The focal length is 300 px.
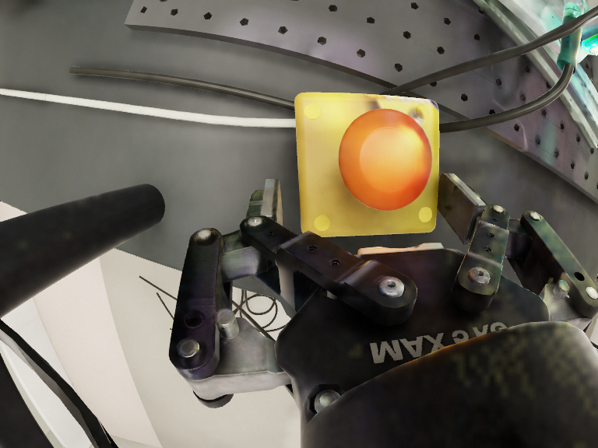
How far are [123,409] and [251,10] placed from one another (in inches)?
68.86

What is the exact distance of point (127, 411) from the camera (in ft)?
3.900

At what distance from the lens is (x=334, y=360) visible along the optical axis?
0.064 metres

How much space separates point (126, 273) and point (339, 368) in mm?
1169

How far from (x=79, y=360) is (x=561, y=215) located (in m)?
1.750

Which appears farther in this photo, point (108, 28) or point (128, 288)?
point (128, 288)

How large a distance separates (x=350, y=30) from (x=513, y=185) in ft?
0.549

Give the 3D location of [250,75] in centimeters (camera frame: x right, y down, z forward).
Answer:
(-3.2, -9.7, 17.9)

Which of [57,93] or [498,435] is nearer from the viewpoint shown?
[498,435]

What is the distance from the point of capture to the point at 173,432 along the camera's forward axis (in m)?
1.214

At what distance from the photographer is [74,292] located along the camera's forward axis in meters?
1.036

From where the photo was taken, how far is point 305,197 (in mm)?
146

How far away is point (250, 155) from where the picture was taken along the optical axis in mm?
191

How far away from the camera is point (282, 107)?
0.179 metres

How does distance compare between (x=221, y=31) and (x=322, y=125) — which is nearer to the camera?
(x=322, y=125)

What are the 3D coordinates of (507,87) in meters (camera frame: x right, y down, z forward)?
(0.151, -0.099, 0.168)

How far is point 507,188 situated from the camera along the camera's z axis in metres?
0.196
